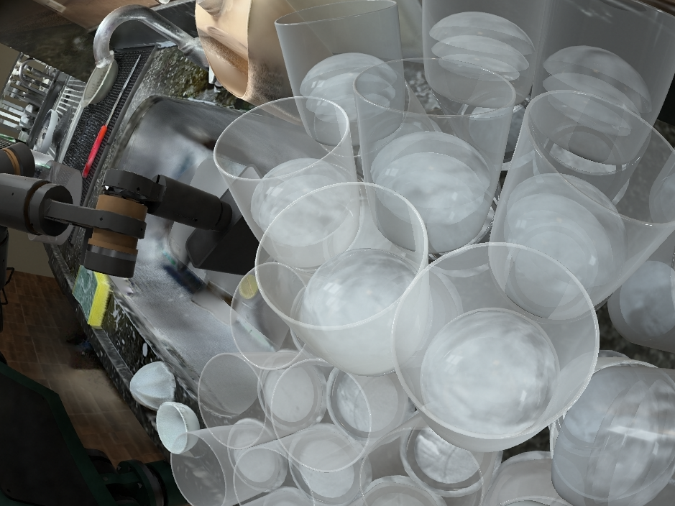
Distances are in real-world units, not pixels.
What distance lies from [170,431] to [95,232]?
26.4 centimetres

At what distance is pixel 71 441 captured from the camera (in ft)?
1.35

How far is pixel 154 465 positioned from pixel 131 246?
1.576ft

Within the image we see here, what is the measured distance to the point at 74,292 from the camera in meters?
0.59

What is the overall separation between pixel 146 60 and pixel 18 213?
512 mm

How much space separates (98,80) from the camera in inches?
29.88

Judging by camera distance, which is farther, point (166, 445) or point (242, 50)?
point (166, 445)

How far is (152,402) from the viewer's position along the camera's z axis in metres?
0.41

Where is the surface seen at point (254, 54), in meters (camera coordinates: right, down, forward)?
(-0.069, -0.164, 0.277)

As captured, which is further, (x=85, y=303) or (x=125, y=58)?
(x=125, y=58)

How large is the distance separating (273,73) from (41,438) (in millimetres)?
522

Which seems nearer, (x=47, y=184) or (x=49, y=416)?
(x=47, y=184)

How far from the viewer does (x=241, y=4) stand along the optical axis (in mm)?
252

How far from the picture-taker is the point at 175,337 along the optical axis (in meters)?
0.54

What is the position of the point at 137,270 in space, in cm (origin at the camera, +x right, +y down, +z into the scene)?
(-40.8, 3.7, 69.8)

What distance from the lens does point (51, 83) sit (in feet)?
4.25

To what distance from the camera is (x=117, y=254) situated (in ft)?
0.98
